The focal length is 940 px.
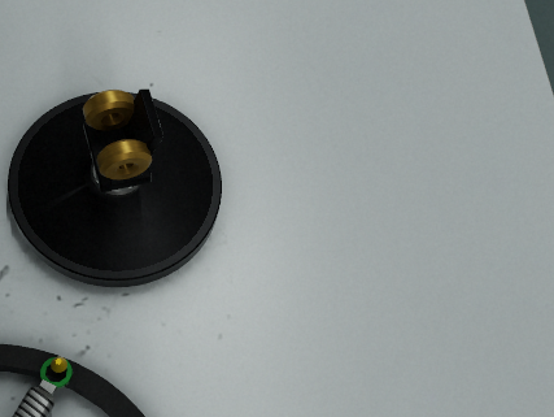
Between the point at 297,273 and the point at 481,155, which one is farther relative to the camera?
the point at 481,155

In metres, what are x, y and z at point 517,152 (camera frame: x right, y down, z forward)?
(0.172, -0.040, 0.668)

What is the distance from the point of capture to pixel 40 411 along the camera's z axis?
1.706ft

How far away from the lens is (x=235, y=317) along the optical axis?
0.584 m

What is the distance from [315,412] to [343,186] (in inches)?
6.16

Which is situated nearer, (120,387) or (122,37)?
(120,387)

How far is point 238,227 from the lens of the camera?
610mm

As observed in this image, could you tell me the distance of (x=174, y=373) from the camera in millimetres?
564

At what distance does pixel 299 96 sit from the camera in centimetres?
65.9

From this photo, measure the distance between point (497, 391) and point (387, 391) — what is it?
73 mm

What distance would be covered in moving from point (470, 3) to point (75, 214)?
0.346 meters

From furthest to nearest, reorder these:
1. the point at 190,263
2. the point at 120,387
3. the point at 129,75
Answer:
the point at 129,75 → the point at 190,263 → the point at 120,387

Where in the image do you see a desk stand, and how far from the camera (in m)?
(88, 156), 0.586 m

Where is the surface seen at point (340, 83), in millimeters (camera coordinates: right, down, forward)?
(45, -89, 669)

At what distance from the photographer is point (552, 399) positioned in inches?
23.40

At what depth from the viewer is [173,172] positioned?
59.4 cm

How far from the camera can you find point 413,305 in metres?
0.606

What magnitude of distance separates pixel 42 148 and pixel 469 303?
0.958 feet
